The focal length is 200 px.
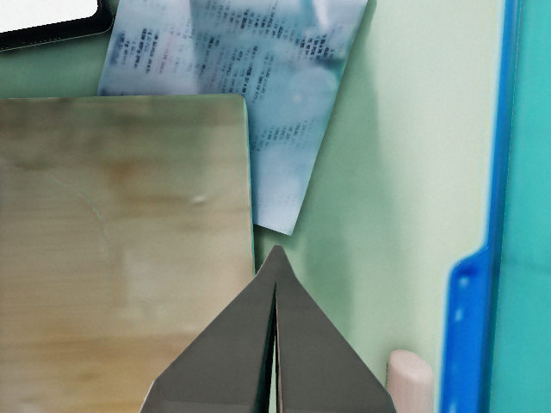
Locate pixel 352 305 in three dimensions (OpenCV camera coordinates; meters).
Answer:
(0.054, 0.070, 0.140)

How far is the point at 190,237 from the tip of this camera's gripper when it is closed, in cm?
5.2

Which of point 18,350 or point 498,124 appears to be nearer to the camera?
point 18,350

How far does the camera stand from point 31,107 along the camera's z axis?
10.9 cm

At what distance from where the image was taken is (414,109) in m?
0.14

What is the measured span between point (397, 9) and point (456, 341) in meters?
0.23

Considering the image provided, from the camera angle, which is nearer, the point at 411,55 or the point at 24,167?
the point at 24,167

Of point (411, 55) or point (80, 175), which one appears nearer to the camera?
point (80, 175)

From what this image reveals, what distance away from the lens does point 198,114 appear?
113mm

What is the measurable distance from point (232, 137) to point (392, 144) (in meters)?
0.11

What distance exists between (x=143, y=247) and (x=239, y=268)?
0.187 feet

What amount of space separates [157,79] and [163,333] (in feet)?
0.52

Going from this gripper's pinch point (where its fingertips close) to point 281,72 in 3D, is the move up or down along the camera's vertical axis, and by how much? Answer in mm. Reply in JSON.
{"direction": "up", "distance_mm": 112}

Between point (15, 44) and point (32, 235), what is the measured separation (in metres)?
0.12

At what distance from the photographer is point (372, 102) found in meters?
0.14

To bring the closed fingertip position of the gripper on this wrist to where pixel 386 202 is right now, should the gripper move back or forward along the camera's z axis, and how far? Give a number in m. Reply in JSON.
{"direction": "forward", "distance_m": 0.029}

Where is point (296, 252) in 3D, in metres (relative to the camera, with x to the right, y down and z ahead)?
(0.015, 0.032, 0.137)

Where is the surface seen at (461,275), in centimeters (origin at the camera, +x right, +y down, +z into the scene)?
(13.3, 4.9, 14.2)

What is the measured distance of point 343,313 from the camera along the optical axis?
0.14 metres

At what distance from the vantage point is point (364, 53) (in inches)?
5.26

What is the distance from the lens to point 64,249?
0.11m

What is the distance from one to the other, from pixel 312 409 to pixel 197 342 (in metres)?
0.03

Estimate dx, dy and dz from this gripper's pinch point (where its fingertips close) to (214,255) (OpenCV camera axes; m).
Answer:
(-0.037, 0.003, 0.008)

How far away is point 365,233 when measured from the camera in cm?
13.8

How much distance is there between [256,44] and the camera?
0.420ft
